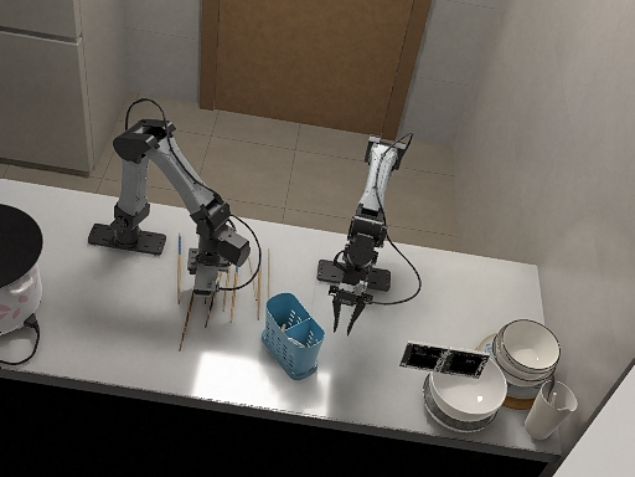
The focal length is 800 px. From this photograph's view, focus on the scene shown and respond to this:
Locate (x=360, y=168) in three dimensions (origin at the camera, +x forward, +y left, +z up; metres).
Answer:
(3.727, -0.200, 0.327)

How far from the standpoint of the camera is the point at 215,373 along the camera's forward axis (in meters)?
1.905

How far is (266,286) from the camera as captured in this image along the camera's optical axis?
83.06 inches

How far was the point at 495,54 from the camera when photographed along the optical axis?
3309mm

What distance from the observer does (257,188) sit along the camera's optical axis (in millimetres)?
3543

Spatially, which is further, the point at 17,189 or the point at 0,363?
the point at 17,189

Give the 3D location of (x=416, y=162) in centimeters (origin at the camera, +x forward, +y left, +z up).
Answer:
(381.2, -47.1, 36.4)

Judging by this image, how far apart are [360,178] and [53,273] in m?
1.889

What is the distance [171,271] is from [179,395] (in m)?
0.380

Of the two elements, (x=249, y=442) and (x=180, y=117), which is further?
(x=180, y=117)

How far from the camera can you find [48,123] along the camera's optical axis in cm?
323.7

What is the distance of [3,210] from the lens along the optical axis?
1903 millimetres

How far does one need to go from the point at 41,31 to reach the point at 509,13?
5.901 feet

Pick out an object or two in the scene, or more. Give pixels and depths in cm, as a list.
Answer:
- blue utensil holder (283, 301): 194.7 cm
- stacked bowl (517, 338): 198.8 cm
- blue container (304, 374): 191.4 cm

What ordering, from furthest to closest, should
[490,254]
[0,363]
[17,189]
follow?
[490,254]
[17,189]
[0,363]

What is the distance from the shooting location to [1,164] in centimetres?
343.3

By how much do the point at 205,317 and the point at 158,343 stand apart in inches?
5.47

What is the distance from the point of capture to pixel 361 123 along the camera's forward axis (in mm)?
3860
